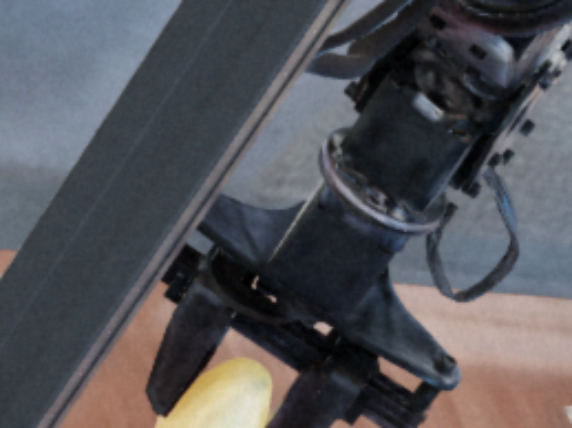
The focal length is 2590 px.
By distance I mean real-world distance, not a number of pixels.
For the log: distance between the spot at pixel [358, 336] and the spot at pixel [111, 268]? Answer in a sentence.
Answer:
A straight line from the spot at pixel [358, 336] to the spot at pixel [111, 268] would be 12.3 inches long.
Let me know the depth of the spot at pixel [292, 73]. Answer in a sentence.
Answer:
The range from the camera to the spot at pixel [292, 73] is 16.9 inches.
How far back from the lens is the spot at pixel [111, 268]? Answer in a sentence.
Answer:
The distance from the camera to the spot at pixel [111, 268] is 17.2 inches.
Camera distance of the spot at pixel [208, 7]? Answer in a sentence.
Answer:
Judging by eye, the spot at pixel [208, 7] is 16.4 inches from the camera.
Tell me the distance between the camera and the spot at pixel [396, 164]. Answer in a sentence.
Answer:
Judging by eye, the spot at pixel [396, 164] is 28.0 inches from the camera.
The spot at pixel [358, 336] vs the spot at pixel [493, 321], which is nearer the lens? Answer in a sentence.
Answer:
Looking at the spot at pixel [358, 336] and the spot at pixel [493, 321], what sits nearer the lens is the spot at pixel [358, 336].
